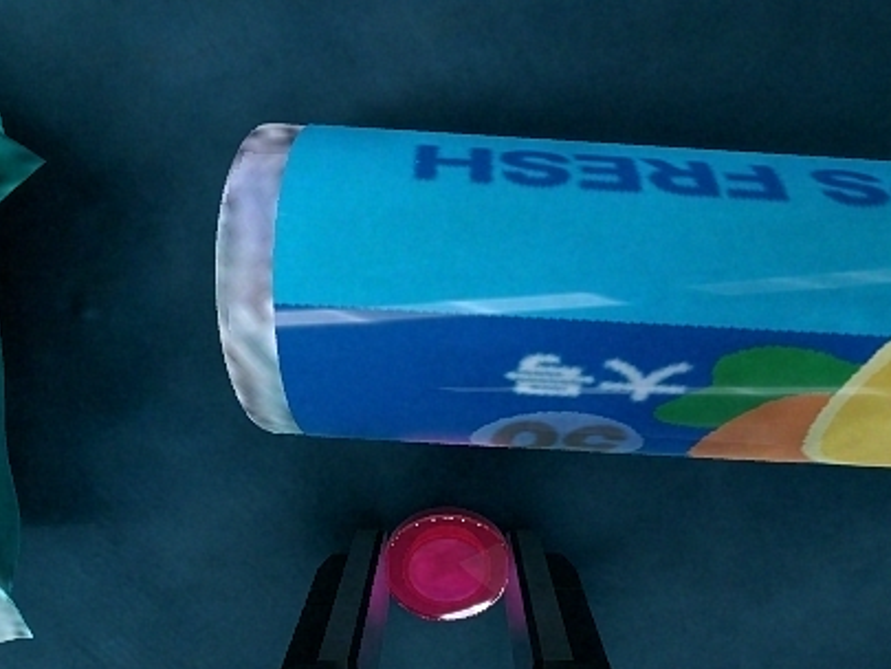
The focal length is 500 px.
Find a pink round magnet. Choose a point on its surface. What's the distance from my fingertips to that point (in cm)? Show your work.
Where the fingertips would meet: at (447, 581), depth ≈ 11.4 cm
Pink round magnet: at (427, 579), depth ≈ 11.6 cm
Forward = object depth − fingertip depth = 11.6 − 11.4 = 0.2 cm
Right of the fingertips ≈ -0.5 cm
Down from the fingertips ≈ 0.1 cm
Straight-line distance = √(forward² + right² + down²) = √(0.2² + (-0.5)² + 0.1²) = 0.5 cm
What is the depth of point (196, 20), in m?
0.085
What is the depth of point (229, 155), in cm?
9.3
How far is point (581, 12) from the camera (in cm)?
8.5
